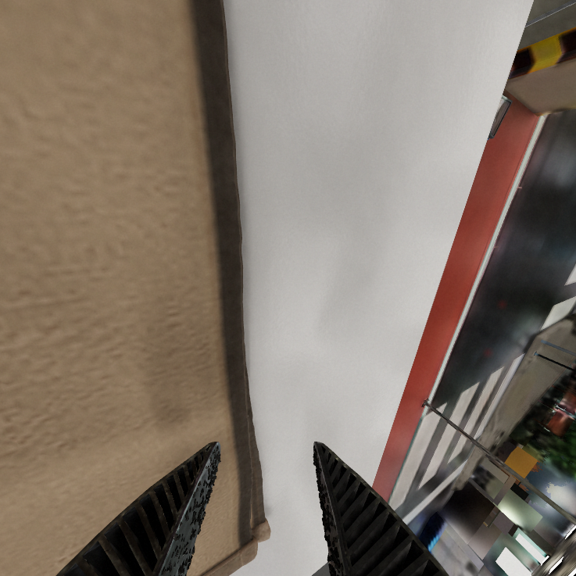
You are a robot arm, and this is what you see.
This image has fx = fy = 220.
What's the z-distance of point (130, 378) from the camera? 3.4 inches
Is point (437, 11) nearer the camera than point (206, 145), or is it the reverse? point (206, 145)
Does point (109, 163) lie beyond 4 inches of the camera? Reply YES or NO. NO
What's the range from the camera to point (104, 302)? 2.9 inches
Tell me the distance between the camera and point (12, 262). 2.5 inches
What's the camera depth reading for point (277, 359)? 5.2 inches
How far is point (277, 359) to point (130, 378)? 2.8 inches
